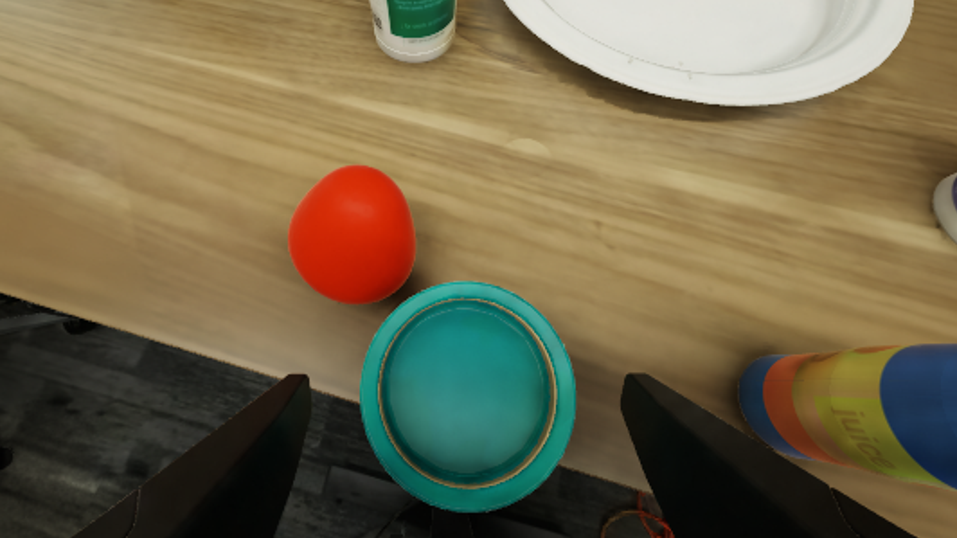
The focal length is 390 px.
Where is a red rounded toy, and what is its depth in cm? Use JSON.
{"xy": [364, 261], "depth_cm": 12.0}
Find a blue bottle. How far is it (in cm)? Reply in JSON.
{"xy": [894, 430], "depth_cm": 9.0}
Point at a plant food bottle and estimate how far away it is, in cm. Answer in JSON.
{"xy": [414, 6], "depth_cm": 16.8}
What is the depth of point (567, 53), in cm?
17.5
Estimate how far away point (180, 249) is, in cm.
16.2
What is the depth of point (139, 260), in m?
0.160
